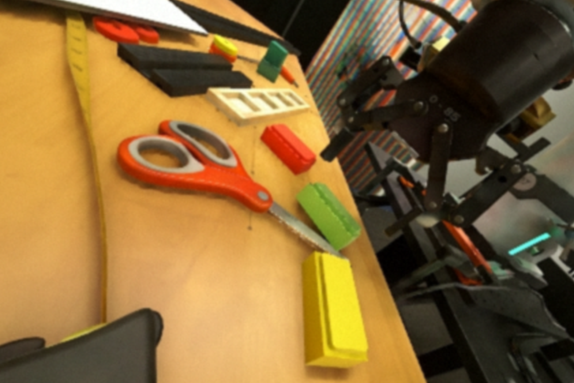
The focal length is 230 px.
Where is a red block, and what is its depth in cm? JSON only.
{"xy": [297, 162], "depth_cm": 25.3}
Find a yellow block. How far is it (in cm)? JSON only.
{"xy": [336, 344], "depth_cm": 12.1}
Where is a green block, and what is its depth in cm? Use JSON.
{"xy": [326, 205], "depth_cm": 20.3}
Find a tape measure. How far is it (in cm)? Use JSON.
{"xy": [37, 382], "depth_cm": 5.7}
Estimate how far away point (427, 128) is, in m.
0.18
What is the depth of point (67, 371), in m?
0.06
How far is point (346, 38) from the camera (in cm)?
126.1
